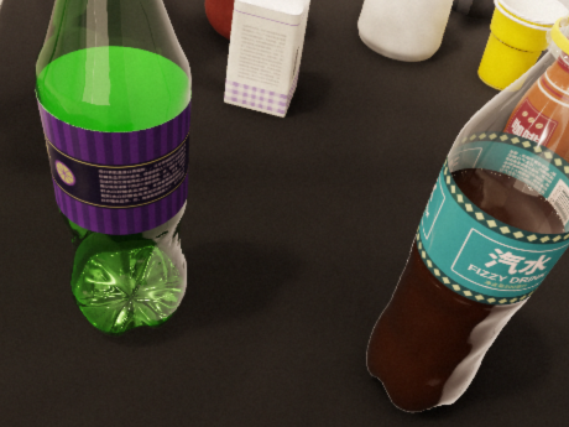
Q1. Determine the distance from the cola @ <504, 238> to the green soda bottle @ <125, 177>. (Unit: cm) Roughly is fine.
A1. 16 cm

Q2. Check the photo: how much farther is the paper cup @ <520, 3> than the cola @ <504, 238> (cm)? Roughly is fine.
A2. 37 cm

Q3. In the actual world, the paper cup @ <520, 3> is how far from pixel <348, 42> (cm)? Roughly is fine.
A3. 18 cm

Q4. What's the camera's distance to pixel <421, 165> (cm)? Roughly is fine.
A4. 50 cm

